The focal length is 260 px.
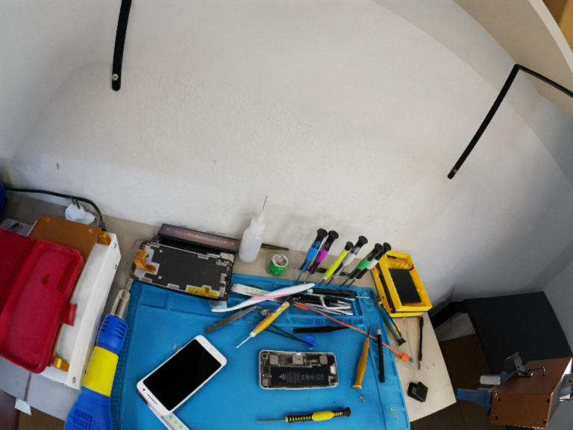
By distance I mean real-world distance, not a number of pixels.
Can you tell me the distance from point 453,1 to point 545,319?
1.692 metres

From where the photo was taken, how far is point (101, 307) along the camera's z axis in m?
0.280

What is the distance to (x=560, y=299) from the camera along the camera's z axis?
1.024m

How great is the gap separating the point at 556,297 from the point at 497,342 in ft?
4.208

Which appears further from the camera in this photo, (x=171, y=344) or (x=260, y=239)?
(x=260, y=239)

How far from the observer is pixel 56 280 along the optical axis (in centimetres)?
21.8

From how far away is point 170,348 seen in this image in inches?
11.84

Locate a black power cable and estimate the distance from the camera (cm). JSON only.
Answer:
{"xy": [101, 223], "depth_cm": 33.9}

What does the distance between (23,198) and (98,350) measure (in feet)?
1.349

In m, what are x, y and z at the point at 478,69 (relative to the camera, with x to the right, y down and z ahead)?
(0.300, -0.226, 0.277)

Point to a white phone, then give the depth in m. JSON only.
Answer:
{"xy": [181, 367], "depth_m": 0.281}

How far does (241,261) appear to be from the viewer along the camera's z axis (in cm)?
45.8

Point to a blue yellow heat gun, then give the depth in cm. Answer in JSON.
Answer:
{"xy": [98, 394], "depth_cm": 18.8}

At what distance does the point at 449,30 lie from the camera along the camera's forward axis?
0.791ft

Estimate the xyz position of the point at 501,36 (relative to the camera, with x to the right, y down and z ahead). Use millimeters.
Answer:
(308, -256, 213)

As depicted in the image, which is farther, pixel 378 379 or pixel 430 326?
pixel 430 326

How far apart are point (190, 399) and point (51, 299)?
214 millimetres

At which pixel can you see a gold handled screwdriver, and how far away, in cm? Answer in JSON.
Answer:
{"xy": [362, 359], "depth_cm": 36.7}

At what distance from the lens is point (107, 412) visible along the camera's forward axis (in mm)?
184

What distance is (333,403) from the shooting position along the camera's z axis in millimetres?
310

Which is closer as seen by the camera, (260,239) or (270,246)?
(260,239)
